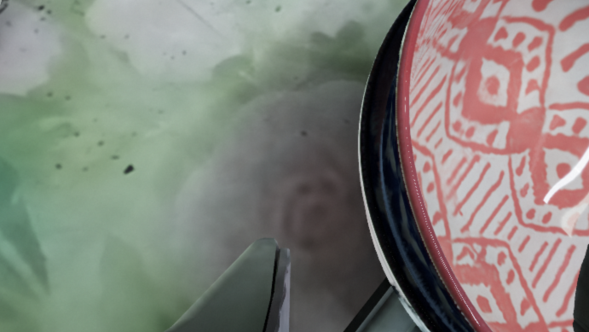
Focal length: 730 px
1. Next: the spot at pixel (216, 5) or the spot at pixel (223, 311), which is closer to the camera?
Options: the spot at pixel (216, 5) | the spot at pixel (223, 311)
the spot at pixel (223, 311)
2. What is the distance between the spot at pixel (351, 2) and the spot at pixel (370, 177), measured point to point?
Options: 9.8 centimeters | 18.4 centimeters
9.8 centimeters
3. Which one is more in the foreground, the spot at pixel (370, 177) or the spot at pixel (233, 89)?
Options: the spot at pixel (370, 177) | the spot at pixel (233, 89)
the spot at pixel (370, 177)
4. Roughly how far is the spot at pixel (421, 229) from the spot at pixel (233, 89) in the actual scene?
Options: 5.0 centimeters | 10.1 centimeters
10.1 centimeters
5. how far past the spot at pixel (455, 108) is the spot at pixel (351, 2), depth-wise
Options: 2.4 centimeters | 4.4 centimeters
4.4 centimeters
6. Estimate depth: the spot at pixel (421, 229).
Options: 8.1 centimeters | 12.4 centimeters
12.4 centimeters
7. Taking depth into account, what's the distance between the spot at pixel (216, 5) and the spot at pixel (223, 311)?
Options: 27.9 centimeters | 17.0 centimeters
17.0 centimeters
